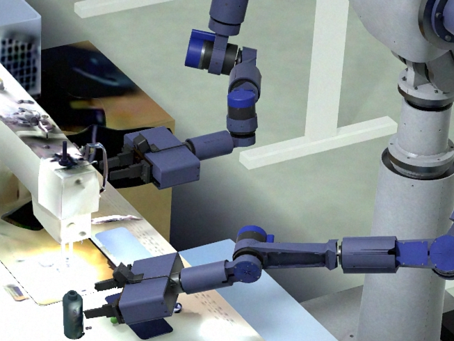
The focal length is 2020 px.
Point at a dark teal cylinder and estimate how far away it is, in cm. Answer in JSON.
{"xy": [73, 314], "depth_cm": 357.9}
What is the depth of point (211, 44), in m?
4.156
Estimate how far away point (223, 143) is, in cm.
384.0
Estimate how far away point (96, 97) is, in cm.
463.5
